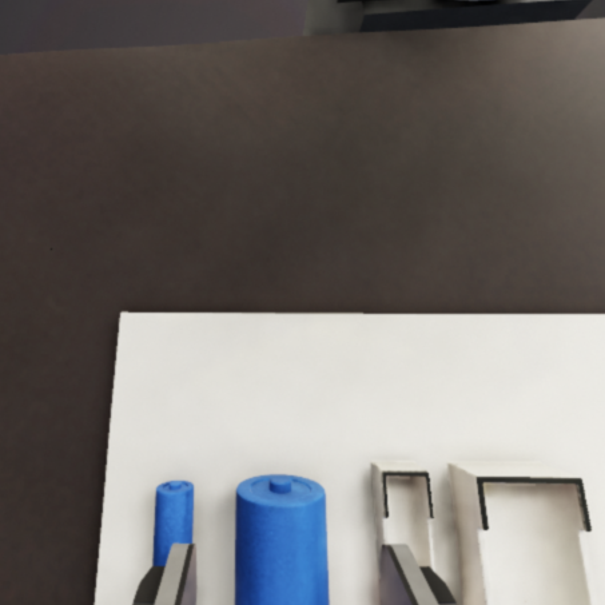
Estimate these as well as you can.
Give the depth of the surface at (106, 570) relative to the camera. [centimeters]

Estimated at 13.7 centimeters.

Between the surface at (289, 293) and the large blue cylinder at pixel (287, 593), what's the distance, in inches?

Straight line: 4.3 inches.

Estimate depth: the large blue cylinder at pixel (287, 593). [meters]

It's about 0.117 meters away.

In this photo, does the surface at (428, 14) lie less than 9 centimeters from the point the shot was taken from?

no

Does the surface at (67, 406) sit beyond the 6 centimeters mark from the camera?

yes

